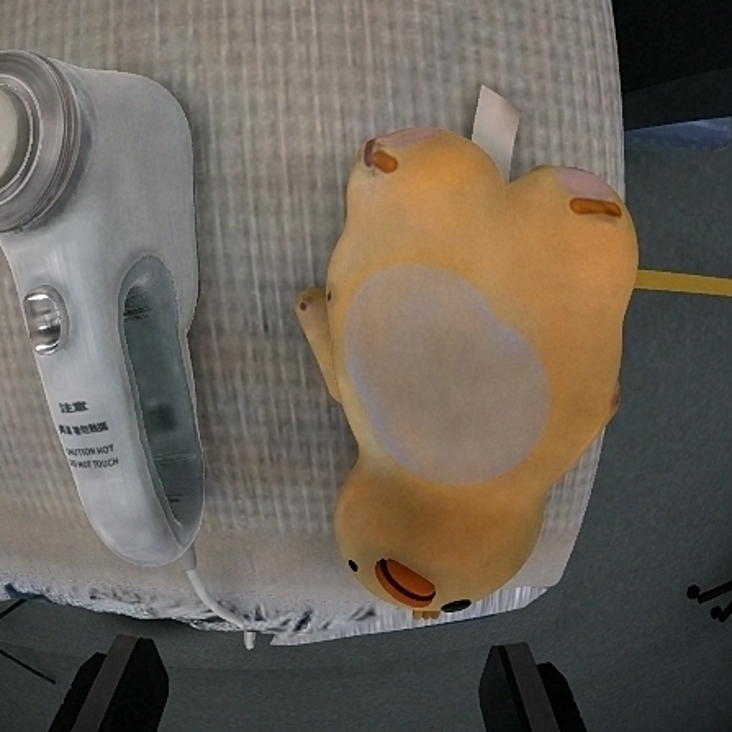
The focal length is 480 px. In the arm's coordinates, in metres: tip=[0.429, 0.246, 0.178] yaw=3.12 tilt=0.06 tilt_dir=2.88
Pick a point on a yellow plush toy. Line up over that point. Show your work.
Yellow plush toy: at (474, 398)
Spot straight below the gripper: (317, 399)
Offset right in the picture ≈ 0.049 m
Offset up in the picture ≈ 0.034 m
Picture right, in the arm's axes = (cos(yaw), sin(yaw)) = (cos(3.12), sin(3.12)) = (-1.000, 0.022)
Picture up, in the arm's axes = (-sin(yaw), cos(yaw)) = (-0.022, -1.000)
Move = offset right · picture right + offset up · picture up = 0.049 · (-1.000, 0.022) + 0.034 · (-0.022, -1.000) = (-0.050, -0.033) m
New position = tip + move = (0.429, 0.246) + (-0.050, -0.033) = (0.379, 0.213) m
Length of the move = √((-0.050)² + (-0.033)²) = 0.060 m
Lined up already (within 0.02 m)? 0.060 ≥ 0.02, so no
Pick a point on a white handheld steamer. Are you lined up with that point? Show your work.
White handheld steamer: at (126, 411)
Spot straight below the gripper: (317, 399)
Offset right in the picture ≈ -0.062 m
Offset up in the picture ≈ 0.031 m, after correcting for the viewing angle (in raw pixels, the point is below the landing spot)
Picture right, in the arm's axes = (cos(yaw), sin(yaw)) = (cos(3.12), sin(3.12)) = (-1.000, 0.022)
Picture up, in the arm's axes = (-sin(yaw), cos(yaw)) = (-0.022, -1.000)
Move = offset right · picture right + offset up · picture up = -0.062 · (-1.000, 0.022) + 0.031 · (-0.022, -1.000) = (0.061, -0.032) m
New position = tip + move = (0.429, 0.246) + (0.061, -0.032) = (0.490, 0.214) m
Length of the move = √(0.061² + (-0.032)²) = 0.069 m
Lined up (within 0.02 m)? 0.069 ≥ 0.02, so no
